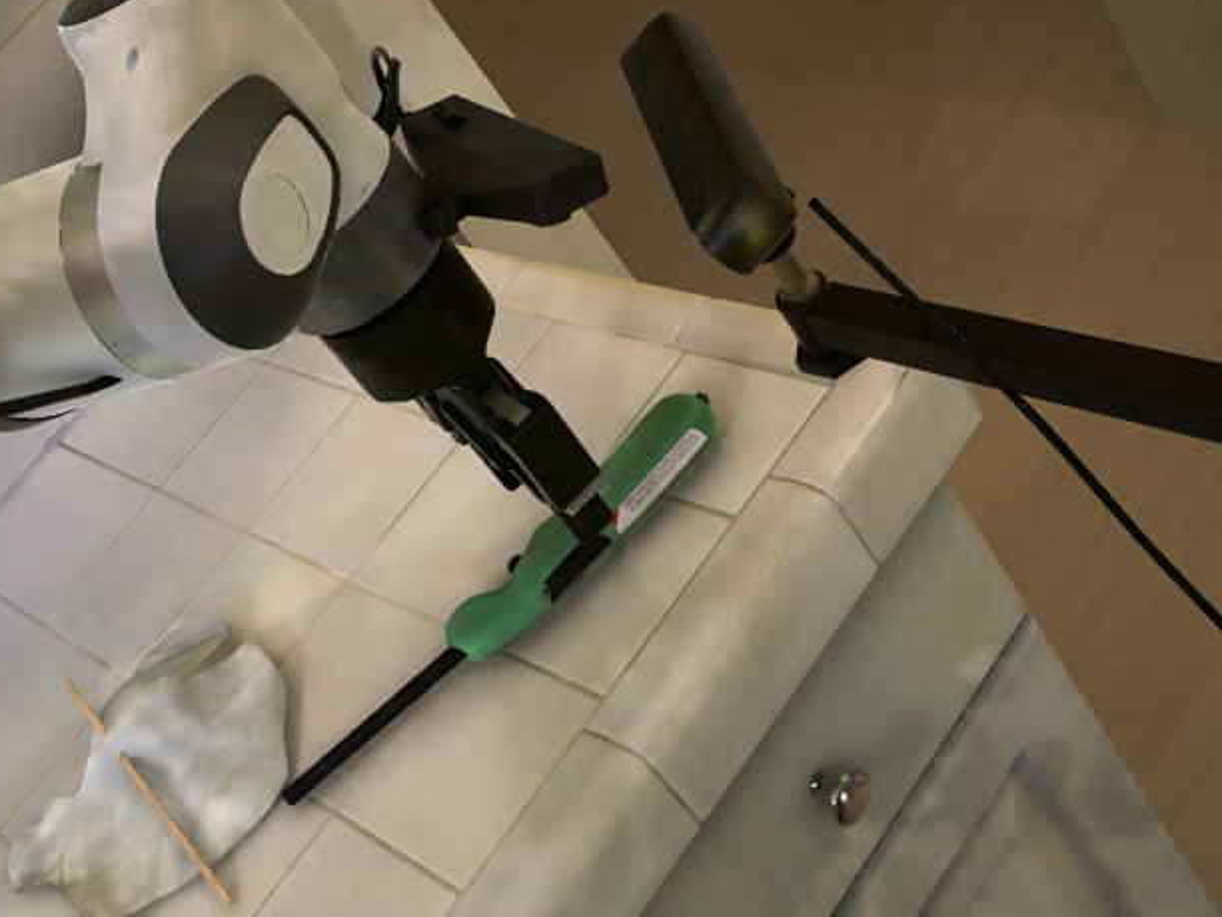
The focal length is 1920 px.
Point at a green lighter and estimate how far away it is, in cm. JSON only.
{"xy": [476, 628], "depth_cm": 96.2}
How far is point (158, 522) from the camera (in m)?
1.223
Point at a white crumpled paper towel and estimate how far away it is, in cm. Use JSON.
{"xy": [214, 784], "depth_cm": 99.3}
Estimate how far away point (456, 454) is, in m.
1.101
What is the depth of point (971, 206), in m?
2.455
